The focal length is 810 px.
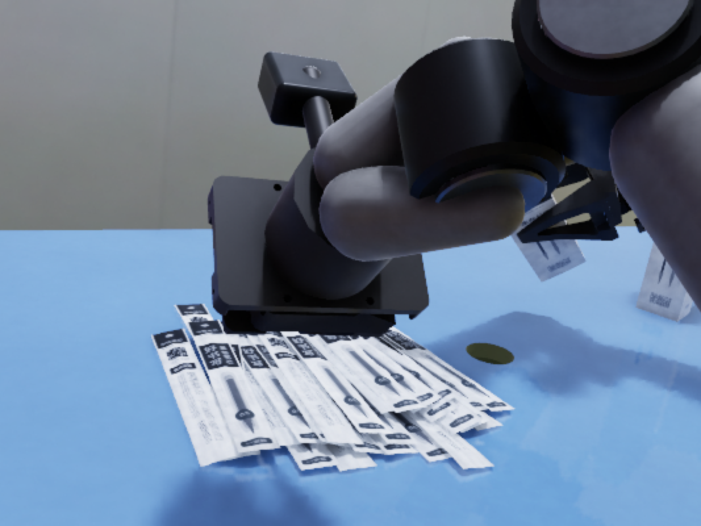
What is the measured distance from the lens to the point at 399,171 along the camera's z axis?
311mm

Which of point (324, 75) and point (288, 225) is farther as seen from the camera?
point (324, 75)

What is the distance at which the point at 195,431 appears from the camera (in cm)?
50.0

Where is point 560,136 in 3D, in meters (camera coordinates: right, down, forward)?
(0.073, -0.044, 0.278)

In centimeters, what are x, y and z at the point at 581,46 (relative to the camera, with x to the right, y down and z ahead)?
(6.9, -6.5, 24.1)

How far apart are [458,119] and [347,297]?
0.390 ft

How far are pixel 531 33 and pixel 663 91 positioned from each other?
0.146 ft

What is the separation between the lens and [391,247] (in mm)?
312

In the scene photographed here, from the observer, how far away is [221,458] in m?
0.475

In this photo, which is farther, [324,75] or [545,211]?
[545,211]

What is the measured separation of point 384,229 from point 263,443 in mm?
225

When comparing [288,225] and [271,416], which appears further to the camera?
[271,416]

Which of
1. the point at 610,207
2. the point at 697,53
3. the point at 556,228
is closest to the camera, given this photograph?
the point at 697,53

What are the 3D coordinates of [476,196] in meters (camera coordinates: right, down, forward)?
(0.045, -0.024, 0.286)

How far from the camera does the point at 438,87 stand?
288 millimetres

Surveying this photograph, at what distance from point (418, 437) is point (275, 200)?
0.740ft

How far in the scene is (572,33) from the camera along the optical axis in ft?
0.798

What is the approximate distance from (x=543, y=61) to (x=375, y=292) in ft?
0.517

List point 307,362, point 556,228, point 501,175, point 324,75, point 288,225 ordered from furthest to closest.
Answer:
point 556,228, point 307,362, point 324,75, point 288,225, point 501,175

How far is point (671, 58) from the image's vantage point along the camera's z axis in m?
0.233

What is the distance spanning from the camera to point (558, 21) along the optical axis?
0.247 metres

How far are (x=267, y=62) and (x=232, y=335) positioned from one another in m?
0.264

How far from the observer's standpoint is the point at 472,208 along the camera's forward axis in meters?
0.286
